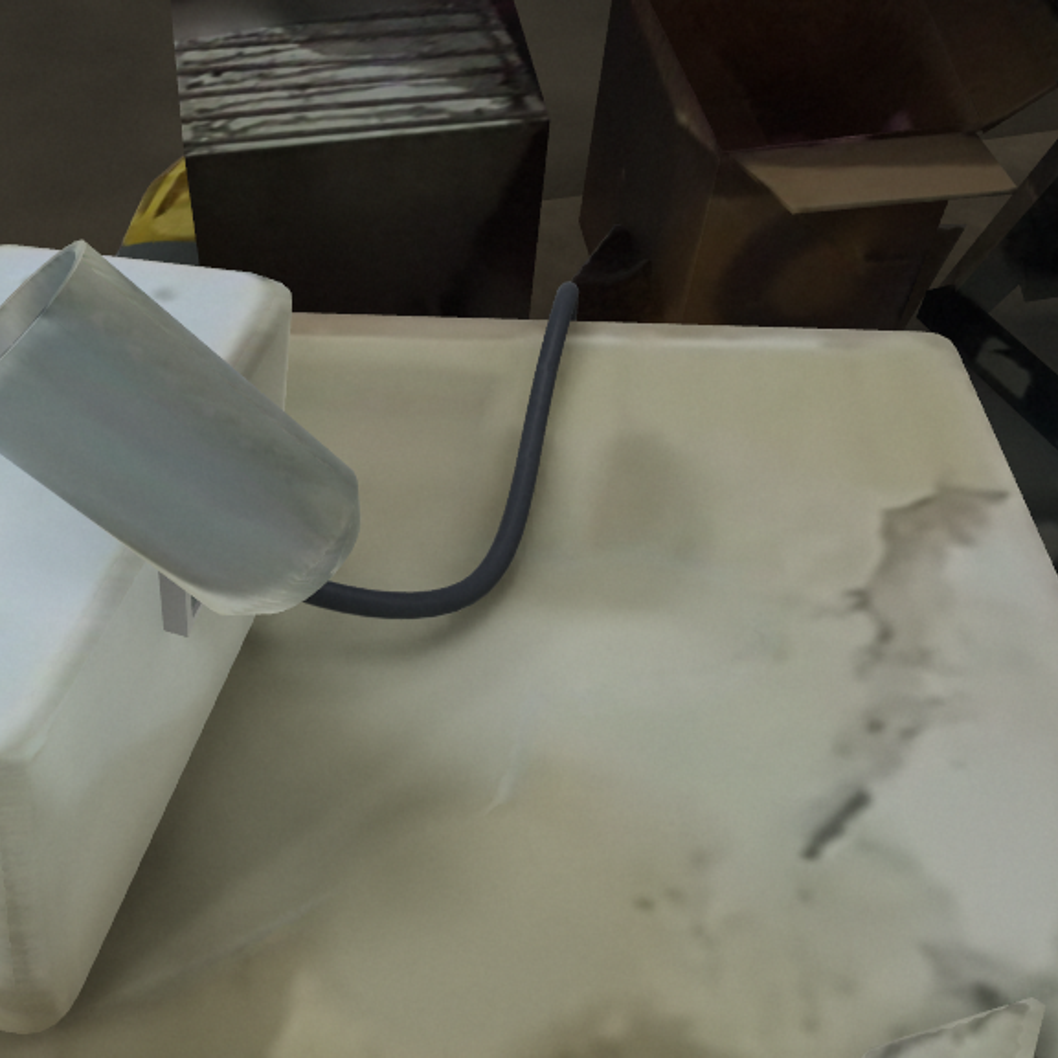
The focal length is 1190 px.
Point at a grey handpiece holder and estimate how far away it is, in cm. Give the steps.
Pixel: (199, 504)
Opposite edges: (95, 523), (230, 365)
Apparent span = √((230 - 95)² + (523 - 365)²) = 208 px
Actual span ≈ 3.0 cm
Distance = focal length × actual span / apparent span = 1190 × 3.0 / 208 = 17.2 cm
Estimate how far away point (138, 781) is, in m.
0.22
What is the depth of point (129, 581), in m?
0.18
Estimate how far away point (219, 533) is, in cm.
17.1
